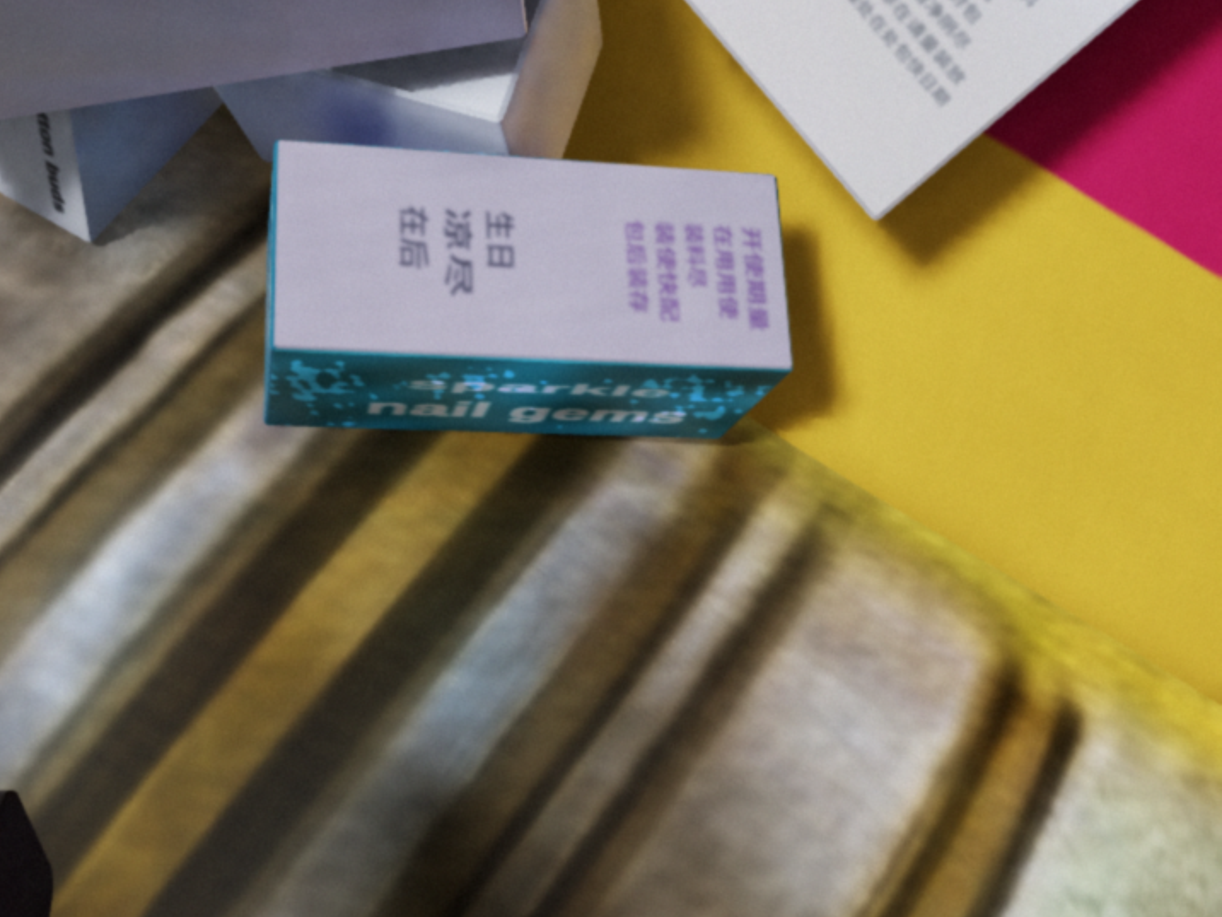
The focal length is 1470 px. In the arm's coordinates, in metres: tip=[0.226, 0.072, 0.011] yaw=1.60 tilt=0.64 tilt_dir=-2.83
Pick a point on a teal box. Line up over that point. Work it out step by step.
Teal box: pixel (693, 294)
Spot straight below the gripper: (749, 560)
Error right in the picture: about -0.006 m
Error up in the picture: about 0.039 m
Picture right, in the arm's axes = (cos(yaw), sin(yaw)) = (cos(1.60), sin(1.60)) = (-0.029, 1.000)
Picture up, in the arm's axes = (-sin(yaw), cos(yaw)) = (-1.000, -0.029)
Move = error right * picture right + error up * picture up = -0.006 * (-0.029, 1.000) + 0.039 * (-1.000, -0.029) = (-0.039, -0.007) m
Target = tip + move = (0.226, 0.072) + (-0.039, -0.007) = (0.187, 0.065) m
Length of the move = sqrt((-0.039)^2 + (-0.007)^2) = 0.040 m
Lined up before moving (within 0.02 m)? 0.040 >= 0.02, so no
